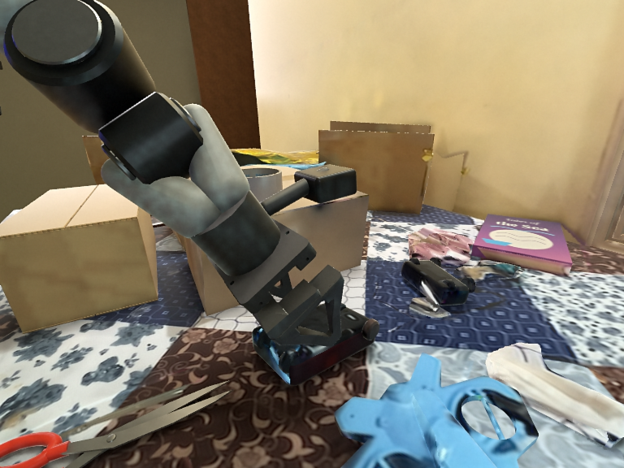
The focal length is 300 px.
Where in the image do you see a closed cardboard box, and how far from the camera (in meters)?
(64, 262), 0.372 meters

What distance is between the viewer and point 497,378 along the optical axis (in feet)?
0.933

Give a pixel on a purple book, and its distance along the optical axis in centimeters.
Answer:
(521, 246), 52.2 centimeters

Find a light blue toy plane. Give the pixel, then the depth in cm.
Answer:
(414, 439), 20.6 cm

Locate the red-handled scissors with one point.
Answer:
(88, 447)

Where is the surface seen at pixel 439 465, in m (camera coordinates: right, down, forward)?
(0.079, 0.143, 0.187)

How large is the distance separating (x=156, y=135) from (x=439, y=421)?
0.266 m

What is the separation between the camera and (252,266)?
225 mm

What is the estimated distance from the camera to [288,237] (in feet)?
0.773

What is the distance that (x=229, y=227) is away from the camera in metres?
0.206

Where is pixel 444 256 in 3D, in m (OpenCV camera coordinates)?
(0.224, 0.038, 0.510)

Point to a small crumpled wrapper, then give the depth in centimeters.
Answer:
(496,268), 48.1 centimeters

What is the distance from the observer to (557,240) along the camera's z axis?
54.3cm

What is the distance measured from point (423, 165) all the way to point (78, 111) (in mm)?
676

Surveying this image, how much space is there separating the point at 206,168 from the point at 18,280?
0.328m

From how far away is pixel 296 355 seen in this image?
0.284 m

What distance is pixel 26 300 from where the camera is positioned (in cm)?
36.7

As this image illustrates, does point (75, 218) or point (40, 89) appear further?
point (75, 218)

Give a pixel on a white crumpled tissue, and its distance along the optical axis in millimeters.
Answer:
(519, 370), 281 millimeters

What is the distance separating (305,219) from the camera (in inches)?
17.01

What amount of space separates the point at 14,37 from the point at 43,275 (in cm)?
30.3

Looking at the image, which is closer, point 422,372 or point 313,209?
point 422,372

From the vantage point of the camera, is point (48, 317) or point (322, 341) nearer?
point (322, 341)
